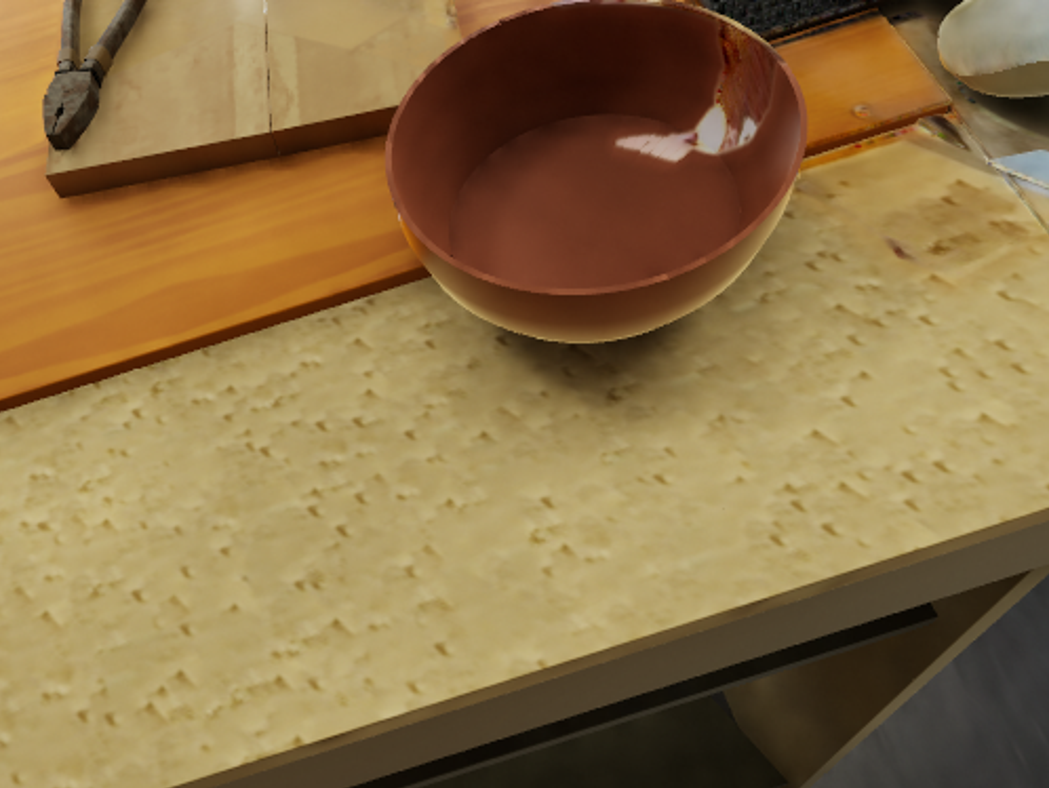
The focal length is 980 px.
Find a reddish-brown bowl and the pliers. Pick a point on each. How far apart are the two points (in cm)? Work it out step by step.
Reddish-brown bowl: at (607, 211), depth ≈ 50.1 cm
Pliers: at (78, 100), depth ≈ 56.4 cm
Gap across the image ≈ 30.4 cm
Depth gap = 56.4 − 50.1 = 6.3 cm
Total distance = √(gap across the image² + depth gap²) = √(30.4² + 6.3²) = 31.0 cm
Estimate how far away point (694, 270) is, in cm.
40.6
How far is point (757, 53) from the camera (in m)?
0.46
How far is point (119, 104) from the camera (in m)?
0.58
